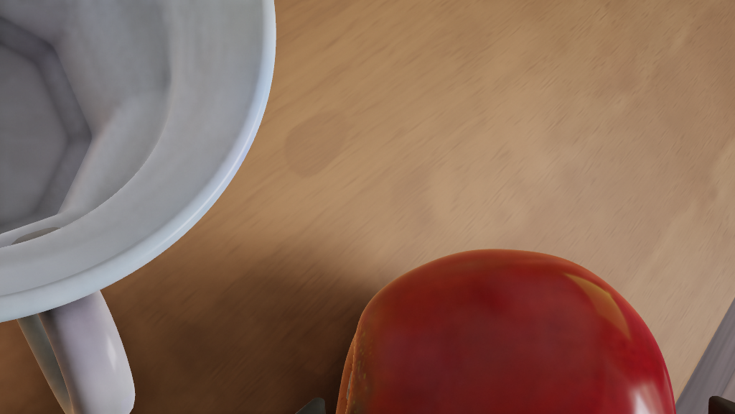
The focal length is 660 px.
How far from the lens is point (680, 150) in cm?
28.9

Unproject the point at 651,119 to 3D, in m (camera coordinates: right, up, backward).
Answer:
(0.120, 0.037, -0.281)

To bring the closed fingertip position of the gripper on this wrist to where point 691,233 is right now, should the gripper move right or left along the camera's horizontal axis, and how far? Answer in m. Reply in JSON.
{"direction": "right", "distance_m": 0.105}

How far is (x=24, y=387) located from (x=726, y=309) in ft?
0.889

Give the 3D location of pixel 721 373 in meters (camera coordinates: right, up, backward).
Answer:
(0.984, -0.463, -1.851)

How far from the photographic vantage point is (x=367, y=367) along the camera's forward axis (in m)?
0.138

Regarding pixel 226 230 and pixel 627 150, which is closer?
pixel 226 230

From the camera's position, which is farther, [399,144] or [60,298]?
[399,144]

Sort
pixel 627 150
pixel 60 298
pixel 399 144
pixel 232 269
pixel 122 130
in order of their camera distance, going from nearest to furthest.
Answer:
pixel 60 298 < pixel 122 130 < pixel 232 269 < pixel 399 144 < pixel 627 150

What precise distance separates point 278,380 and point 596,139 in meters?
0.159

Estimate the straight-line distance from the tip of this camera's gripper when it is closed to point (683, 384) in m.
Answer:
0.153

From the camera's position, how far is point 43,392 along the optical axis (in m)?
0.146

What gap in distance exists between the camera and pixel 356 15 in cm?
20.8

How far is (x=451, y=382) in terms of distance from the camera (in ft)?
0.411

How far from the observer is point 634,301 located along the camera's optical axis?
0.840ft

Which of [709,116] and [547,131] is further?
[709,116]

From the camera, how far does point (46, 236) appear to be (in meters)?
0.087

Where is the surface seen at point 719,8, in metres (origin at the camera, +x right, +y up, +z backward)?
(0.172, 0.097, -0.325)

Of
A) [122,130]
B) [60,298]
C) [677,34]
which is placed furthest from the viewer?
[677,34]

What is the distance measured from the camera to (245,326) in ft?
0.566

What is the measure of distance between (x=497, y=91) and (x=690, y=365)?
0.453 feet

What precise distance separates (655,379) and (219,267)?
0.344 feet

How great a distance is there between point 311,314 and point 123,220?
0.102m

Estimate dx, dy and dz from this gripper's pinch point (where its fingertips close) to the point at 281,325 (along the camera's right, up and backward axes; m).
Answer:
(-0.056, 0.018, -0.034)

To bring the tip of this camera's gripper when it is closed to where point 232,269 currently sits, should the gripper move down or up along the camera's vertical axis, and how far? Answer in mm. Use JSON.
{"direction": "up", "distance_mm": 34}

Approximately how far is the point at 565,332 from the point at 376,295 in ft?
0.144

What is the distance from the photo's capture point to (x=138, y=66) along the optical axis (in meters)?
0.123
